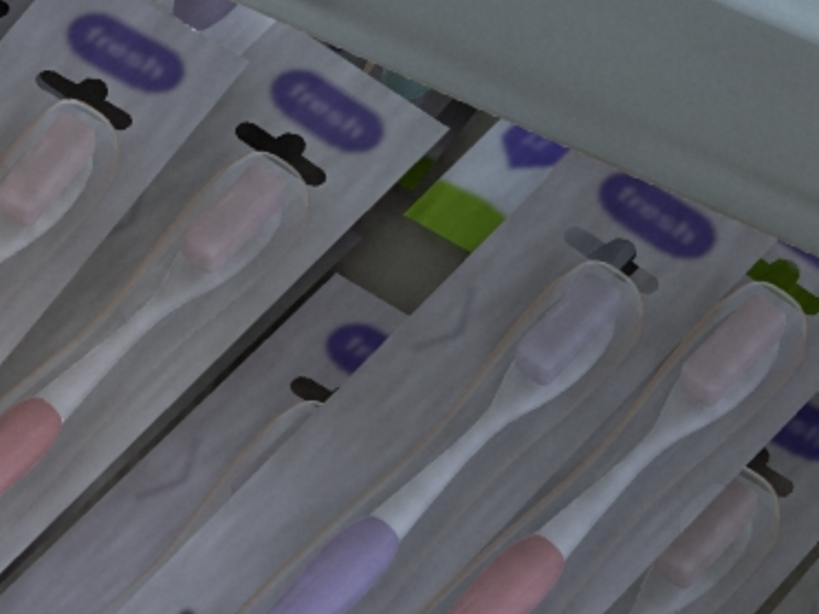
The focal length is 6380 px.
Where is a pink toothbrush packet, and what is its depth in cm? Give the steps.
Pixel: (736, 386)
Opposite edges: (541, 487), (635, 578)
Span in pixels = sqrt((635 - 541)^2 + (578 - 487)^2) = 131 px
True span: about 2.7 cm
Depth = focal length * true span / span in pixels = 6380 * 2.7 / 131 = 131.5 cm
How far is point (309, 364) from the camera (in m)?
1.31
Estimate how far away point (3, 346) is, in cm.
128.3
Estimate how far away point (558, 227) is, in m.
1.31
